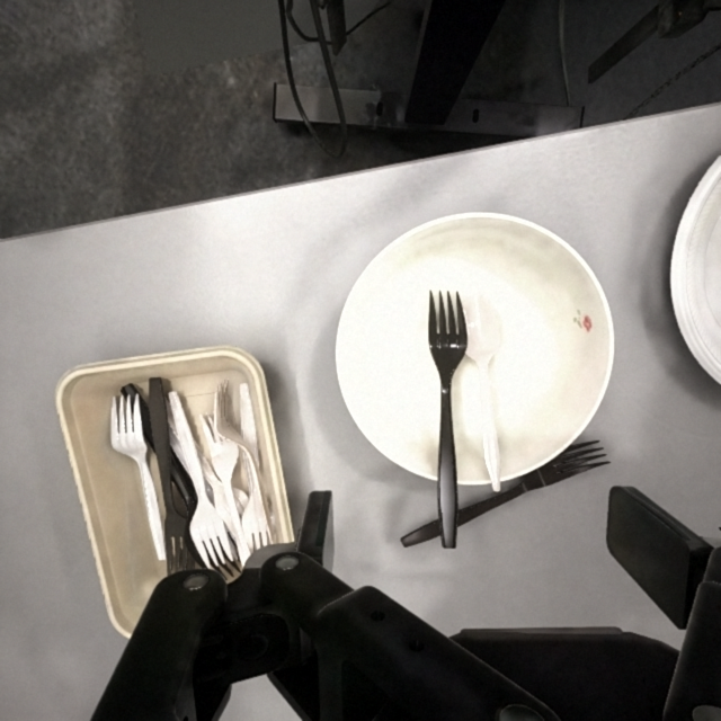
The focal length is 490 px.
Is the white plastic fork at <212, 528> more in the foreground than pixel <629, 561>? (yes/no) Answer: No
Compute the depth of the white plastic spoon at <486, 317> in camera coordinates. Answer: Approx. 368 mm
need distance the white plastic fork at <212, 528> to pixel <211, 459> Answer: Approx. 55 mm
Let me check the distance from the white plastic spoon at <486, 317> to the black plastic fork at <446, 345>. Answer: Approx. 52 mm
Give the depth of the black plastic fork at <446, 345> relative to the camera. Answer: Approx. 337 mm
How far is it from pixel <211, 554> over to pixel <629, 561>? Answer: Approx. 331 mm
